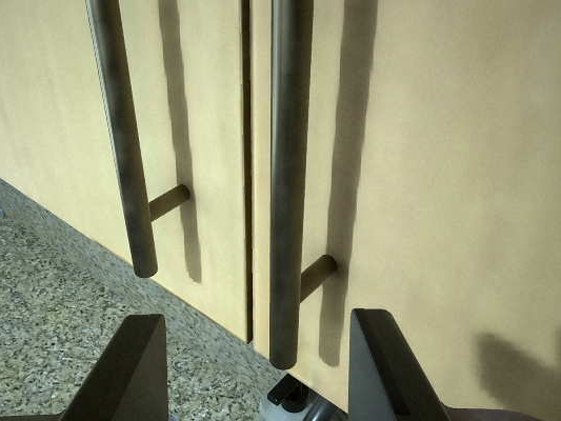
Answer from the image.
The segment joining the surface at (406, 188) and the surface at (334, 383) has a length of 5 inches.
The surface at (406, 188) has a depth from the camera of 8 inches.
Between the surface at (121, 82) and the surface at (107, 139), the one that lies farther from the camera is the surface at (107, 139).
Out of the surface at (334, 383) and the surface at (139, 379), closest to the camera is the surface at (139, 379).
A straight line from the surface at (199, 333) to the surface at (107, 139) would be 29 inches long.
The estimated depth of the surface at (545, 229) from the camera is 7 inches.
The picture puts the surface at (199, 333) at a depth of 41 inches.
